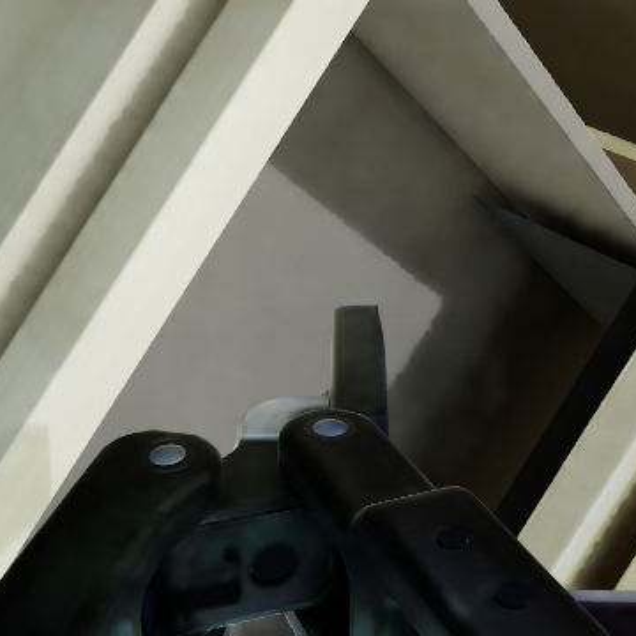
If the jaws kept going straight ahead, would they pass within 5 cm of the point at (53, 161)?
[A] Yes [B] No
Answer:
B
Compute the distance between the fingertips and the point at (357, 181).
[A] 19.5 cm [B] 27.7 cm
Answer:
B
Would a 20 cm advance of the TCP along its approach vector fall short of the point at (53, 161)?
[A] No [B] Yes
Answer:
A
